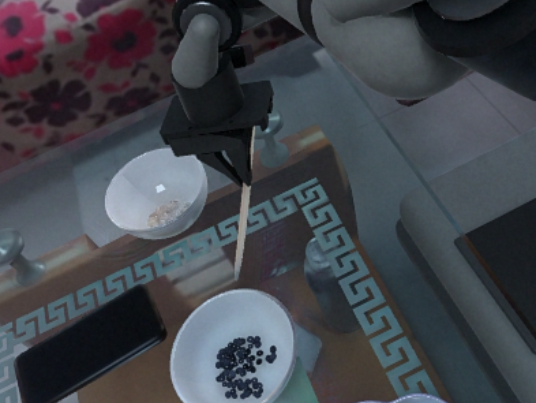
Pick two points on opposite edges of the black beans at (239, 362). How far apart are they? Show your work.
Real span ≈ 4.8 cm
Edge pixels: (239, 337), (239, 390)
Span in the image = 390 - 337 = 53 px
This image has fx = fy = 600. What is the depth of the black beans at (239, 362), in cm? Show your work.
Distance from the camera = focal length × real span / span in the image = 600 × 4.8 / 53 = 54.3 cm
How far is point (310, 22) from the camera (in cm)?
33.4
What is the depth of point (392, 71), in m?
0.28
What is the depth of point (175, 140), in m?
0.56
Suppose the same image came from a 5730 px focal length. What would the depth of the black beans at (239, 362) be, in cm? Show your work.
Distance from the camera = focal length × real span / span in the image = 5730 × 4.8 / 53 = 518.9 cm
